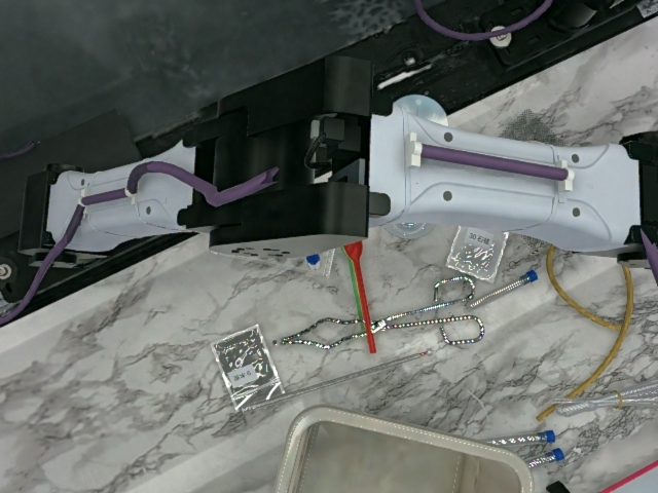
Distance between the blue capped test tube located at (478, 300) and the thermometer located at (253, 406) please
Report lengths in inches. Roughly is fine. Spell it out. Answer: eleven inches
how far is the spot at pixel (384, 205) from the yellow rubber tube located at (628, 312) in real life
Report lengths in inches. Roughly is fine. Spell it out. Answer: nineteen inches
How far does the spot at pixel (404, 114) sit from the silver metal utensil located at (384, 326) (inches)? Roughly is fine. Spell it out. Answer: fifteen inches
